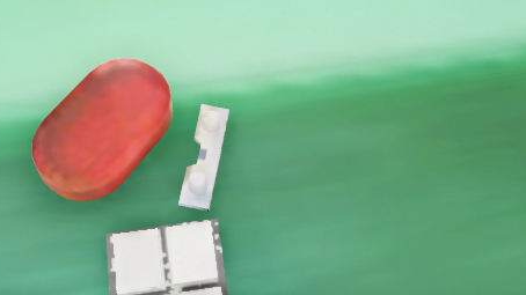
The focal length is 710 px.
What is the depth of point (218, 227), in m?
0.245
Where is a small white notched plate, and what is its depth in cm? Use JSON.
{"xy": [205, 130], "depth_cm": 26.2}
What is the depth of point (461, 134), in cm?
27.3
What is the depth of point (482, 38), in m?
0.296
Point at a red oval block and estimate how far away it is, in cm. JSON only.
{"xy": [134, 113], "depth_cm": 24.8}
